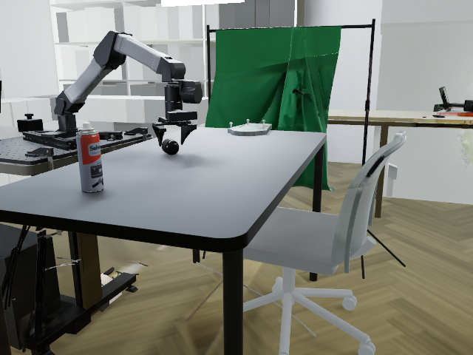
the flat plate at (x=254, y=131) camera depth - 181 cm
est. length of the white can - 17 cm
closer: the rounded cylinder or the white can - the white can
